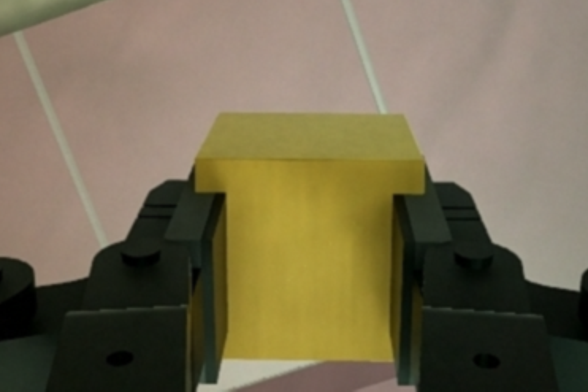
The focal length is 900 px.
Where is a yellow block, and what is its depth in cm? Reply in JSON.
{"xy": [316, 300], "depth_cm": 13.8}
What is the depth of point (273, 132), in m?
0.151
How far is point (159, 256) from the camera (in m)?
0.112
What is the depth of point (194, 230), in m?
0.122
